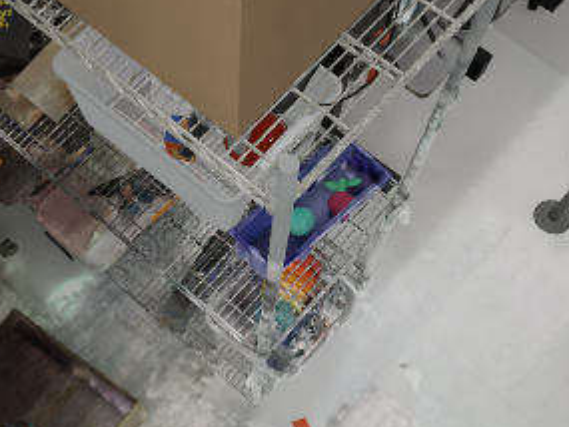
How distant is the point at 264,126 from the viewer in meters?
2.013

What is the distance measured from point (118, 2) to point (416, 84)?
1.164 m

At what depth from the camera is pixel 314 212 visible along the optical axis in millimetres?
1994

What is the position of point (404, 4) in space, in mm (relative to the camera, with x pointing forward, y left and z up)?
(2135, -284, 505)

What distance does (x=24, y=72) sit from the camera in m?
1.867

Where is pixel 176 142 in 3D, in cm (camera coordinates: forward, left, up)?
(195.2, 25.2, 16.4)

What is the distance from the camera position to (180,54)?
1055 mm

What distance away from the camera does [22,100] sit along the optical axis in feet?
6.347

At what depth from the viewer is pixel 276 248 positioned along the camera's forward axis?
1.251 meters

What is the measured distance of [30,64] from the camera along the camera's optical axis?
1.875m

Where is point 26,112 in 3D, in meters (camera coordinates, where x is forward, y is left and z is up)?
(1.984, 0.623, 0.245)

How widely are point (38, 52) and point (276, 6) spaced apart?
1120 millimetres

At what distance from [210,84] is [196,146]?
0.348 ft

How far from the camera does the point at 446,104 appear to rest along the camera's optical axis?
1632 mm

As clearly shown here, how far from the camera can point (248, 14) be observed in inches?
35.50
